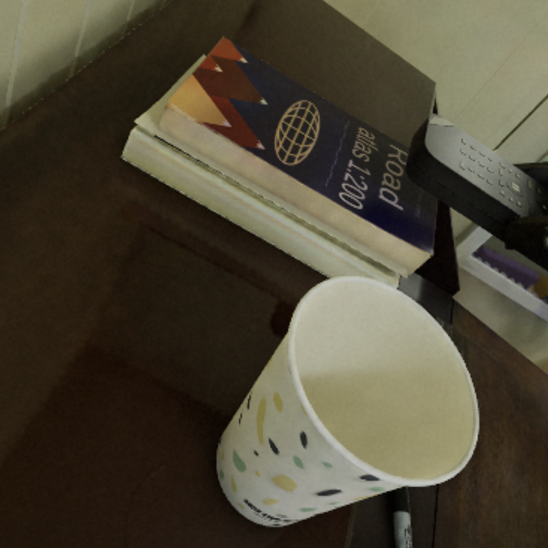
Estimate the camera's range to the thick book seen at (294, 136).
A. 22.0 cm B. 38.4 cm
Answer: B
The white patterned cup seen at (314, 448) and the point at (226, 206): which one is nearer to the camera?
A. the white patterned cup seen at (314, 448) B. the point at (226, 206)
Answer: A
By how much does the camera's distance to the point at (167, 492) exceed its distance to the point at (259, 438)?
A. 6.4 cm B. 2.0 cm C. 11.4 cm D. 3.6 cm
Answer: D
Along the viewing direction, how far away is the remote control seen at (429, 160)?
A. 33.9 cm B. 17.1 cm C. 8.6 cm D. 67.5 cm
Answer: A
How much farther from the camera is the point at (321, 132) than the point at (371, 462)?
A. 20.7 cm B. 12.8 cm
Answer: B
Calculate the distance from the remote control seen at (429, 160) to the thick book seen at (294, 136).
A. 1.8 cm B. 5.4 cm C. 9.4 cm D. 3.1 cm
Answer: C
